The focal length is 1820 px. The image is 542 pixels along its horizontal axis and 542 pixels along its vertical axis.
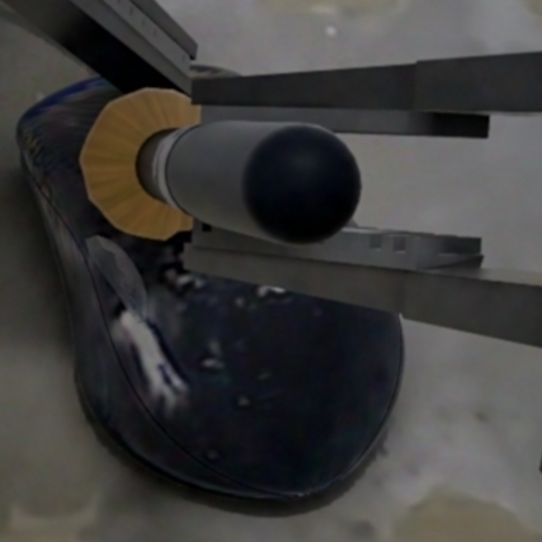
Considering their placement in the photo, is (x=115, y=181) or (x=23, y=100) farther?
(x=23, y=100)

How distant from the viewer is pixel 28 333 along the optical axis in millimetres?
358

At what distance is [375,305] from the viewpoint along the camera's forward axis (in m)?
0.228

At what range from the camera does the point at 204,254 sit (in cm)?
25.1

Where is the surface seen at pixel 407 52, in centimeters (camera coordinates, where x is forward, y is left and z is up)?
(42.7, -3.2, 5.1)

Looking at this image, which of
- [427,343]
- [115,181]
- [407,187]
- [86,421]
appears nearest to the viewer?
[115,181]

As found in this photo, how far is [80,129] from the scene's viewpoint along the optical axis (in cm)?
35.6

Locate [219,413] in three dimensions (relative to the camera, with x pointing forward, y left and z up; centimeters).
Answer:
(33.0, 0.9, -2.6)

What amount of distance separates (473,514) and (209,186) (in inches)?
5.87

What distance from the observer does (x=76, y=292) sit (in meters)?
0.353

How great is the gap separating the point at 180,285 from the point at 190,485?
38 mm

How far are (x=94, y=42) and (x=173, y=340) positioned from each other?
0.192ft

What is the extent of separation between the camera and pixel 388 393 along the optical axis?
34.7cm

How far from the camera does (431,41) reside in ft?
1.412

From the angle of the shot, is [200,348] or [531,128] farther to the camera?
[531,128]

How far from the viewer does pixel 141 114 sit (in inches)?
12.41

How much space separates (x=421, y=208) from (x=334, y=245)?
167 millimetres
